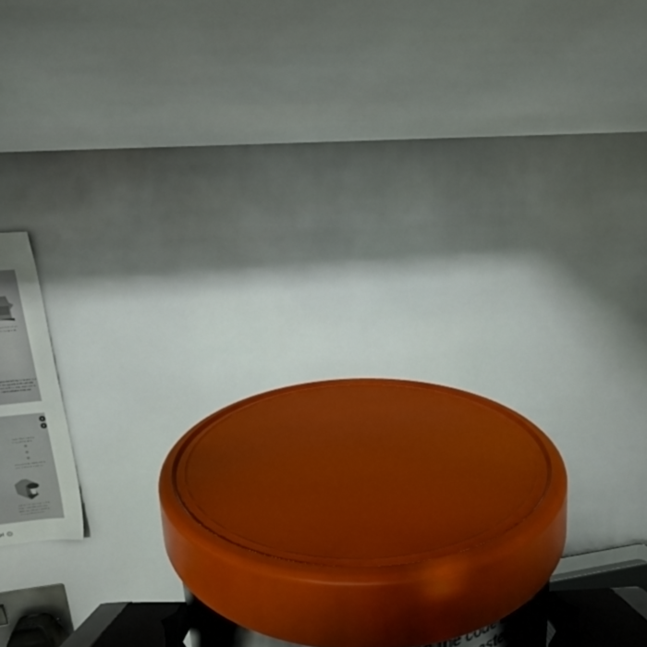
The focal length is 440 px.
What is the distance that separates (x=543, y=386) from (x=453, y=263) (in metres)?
0.18

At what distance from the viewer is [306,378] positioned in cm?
44.0

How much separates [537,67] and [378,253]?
0.22 meters

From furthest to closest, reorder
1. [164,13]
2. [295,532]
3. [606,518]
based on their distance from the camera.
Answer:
[606,518] > [164,13] > [295,532]

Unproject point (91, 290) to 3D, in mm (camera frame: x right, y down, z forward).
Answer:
(-207, -29, 394)

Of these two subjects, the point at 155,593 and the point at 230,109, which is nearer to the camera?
the point at 230,109

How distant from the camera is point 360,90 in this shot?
0.814 feet

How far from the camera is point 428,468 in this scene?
3.07 inches

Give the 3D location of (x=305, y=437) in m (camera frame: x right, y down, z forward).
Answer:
(-0.004, 0.024, 0.092)

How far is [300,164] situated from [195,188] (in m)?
0.10

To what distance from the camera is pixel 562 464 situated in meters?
0.07

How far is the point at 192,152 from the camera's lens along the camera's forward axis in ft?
1.26

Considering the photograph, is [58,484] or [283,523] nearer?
[283,523]

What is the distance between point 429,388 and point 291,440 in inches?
1.70

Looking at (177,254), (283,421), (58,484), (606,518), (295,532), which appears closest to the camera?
(295,532)

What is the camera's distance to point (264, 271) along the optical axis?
0.41 m

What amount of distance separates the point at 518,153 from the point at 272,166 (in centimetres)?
23.7

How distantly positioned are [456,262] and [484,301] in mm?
53

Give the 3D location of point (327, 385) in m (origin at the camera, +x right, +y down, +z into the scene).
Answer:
(0.001, 0.017, 0.123)

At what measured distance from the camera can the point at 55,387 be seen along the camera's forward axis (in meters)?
0.41

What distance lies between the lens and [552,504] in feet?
0.21

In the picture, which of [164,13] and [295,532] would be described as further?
[164,13]

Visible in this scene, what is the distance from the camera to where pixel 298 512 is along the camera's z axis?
0.07m
